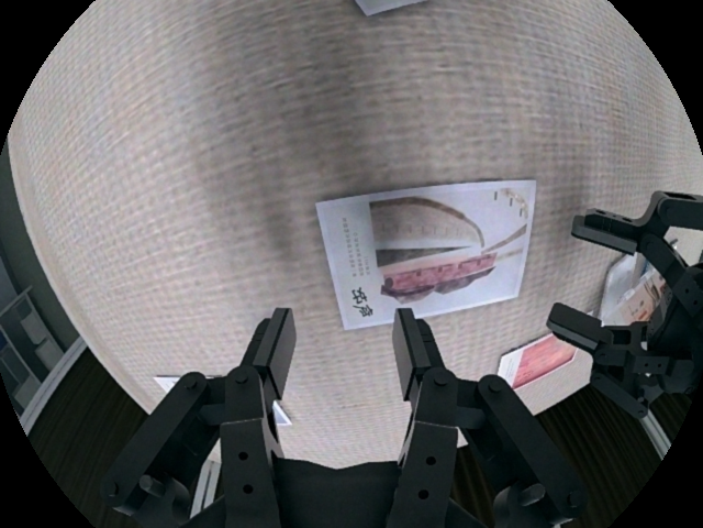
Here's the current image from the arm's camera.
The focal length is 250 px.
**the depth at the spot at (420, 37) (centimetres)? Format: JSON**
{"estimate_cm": 9.4}

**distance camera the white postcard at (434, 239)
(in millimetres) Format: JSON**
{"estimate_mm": 145}

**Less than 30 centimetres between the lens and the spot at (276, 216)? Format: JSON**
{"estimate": true}

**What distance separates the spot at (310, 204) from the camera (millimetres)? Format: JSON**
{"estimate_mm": 135}

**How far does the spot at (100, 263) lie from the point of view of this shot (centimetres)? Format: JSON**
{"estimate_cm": 13.9}

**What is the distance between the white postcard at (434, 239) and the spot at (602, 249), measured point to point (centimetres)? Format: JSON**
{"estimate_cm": 19.7}

